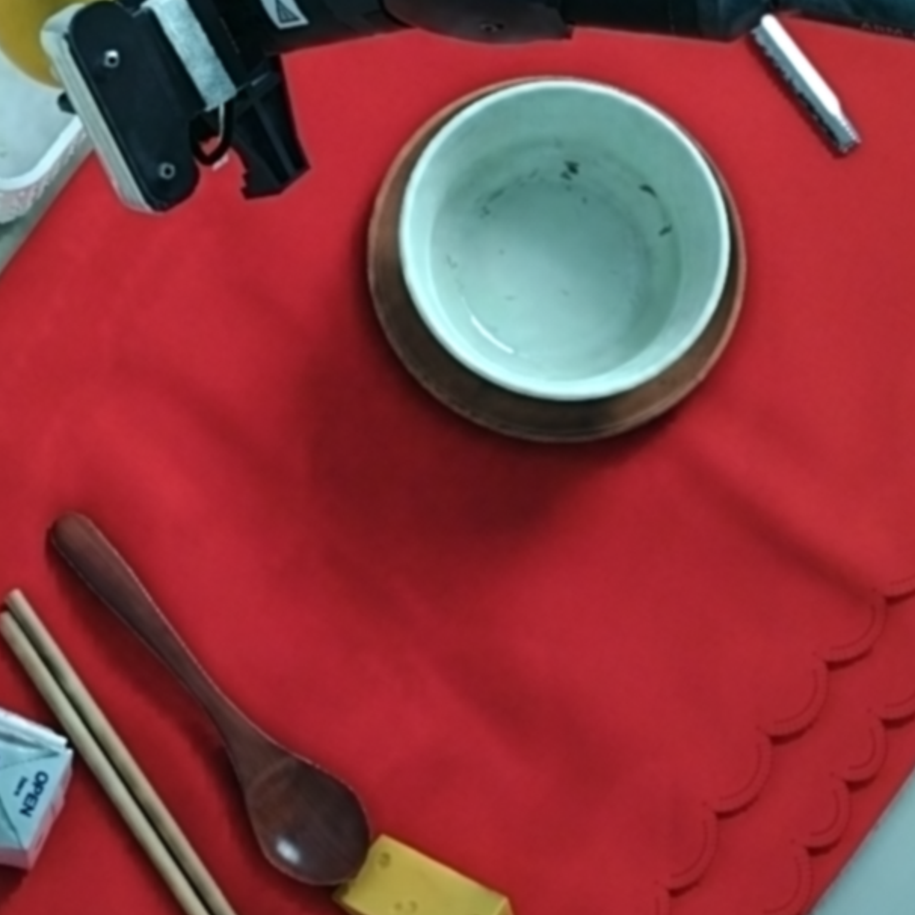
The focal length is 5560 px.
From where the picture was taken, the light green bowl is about 2.2 m away.
